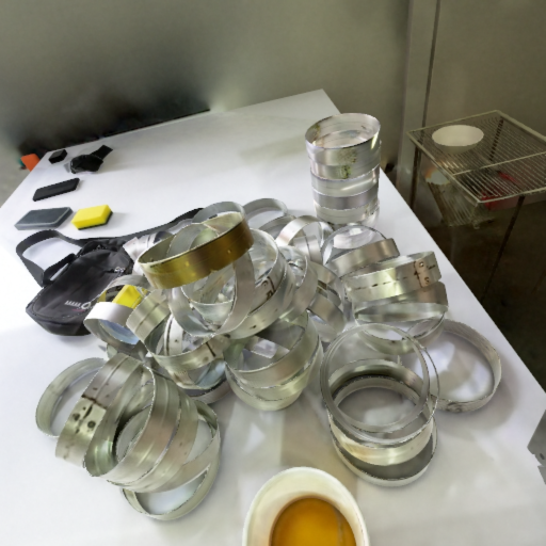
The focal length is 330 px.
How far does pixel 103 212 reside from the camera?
36.03 inches

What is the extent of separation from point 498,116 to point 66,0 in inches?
70.63

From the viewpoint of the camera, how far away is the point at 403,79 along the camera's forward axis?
4.665 ft

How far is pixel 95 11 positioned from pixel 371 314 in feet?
4.581

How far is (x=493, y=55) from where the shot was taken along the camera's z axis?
1.347m

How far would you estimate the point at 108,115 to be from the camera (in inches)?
54.70

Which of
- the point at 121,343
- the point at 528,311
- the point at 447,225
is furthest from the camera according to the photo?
the point at 447,225

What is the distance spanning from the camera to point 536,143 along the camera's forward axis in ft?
5.402

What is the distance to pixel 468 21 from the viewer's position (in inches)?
49.40

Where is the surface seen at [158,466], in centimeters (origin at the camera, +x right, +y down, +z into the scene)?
(-12.3, 20.7, 35.6)

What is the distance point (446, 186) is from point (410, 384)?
163.8 cm

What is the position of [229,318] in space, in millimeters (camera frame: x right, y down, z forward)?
(-44, 46, 338)

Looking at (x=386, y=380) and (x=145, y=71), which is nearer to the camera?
(x=386, y=380)

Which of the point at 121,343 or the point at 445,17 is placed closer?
the point at 121,343

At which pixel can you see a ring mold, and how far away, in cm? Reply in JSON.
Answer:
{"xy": [44, 407], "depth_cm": 53.0}

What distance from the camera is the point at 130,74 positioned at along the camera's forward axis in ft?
4.251

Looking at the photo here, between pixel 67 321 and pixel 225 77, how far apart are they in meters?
1.150

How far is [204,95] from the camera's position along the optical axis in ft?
4.520
